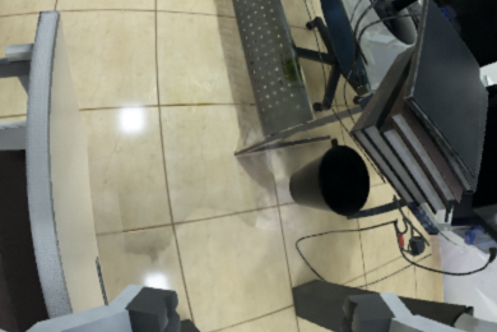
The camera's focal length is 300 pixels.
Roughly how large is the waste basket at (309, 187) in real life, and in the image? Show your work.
True size ≈ 34.9 cm
Edge pixels: (289, 180), (369, 180)
Apparent size = 369 - 289 = 80 px
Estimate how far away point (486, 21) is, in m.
0.531
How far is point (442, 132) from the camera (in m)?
0.406
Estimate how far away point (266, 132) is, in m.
1.085
